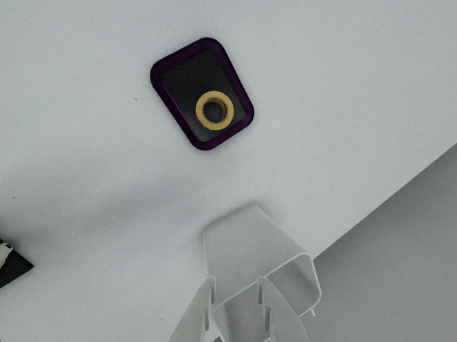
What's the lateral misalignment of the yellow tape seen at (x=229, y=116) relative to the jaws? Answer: left by 0.7 cm
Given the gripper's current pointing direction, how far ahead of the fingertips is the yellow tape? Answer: about 10.5 cm
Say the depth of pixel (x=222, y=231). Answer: about 18.9 cm
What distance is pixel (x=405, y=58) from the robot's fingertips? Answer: about 40.8 cm
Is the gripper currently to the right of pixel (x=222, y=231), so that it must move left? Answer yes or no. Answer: yes
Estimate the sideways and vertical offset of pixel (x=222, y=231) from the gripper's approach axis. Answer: left by 1.5 cm / down by 4.1 cm
